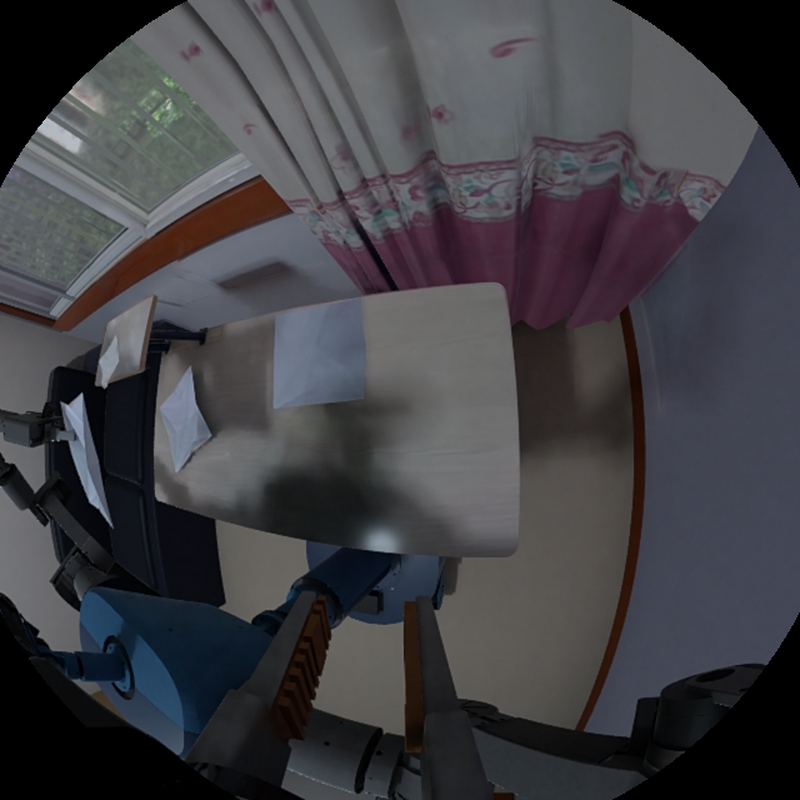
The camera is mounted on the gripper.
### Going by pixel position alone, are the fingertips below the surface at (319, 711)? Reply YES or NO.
NO.

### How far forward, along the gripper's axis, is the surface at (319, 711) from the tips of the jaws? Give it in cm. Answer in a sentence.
Looking down the gripper's axis, the fingertips are behind the surface at (319, 711) by 13.0 centimeters.

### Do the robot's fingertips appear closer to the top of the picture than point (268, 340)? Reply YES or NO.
NO.

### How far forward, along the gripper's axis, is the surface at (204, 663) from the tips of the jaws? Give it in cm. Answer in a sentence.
Looking down the gripper's axis, the fingertips are behind the surface at (204, 663) by 12.8 centimeters.

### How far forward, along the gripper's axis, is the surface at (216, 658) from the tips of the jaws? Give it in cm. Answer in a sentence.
Looking down the gripper's axis, the fingertips are behind the surface at (216, 658) by 15.0 centimeters.

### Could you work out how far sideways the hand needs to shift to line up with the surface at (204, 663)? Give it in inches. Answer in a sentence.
The horizontal offset in the image from the tool tip to the surface at (204, 663) is 8.2 inches left.

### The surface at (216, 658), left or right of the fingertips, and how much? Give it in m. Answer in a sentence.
Centering the tool tip on the surface at (216, 658) calls for a sideways translation of 0.206 meters left.

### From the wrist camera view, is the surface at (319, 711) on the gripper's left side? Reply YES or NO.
YES

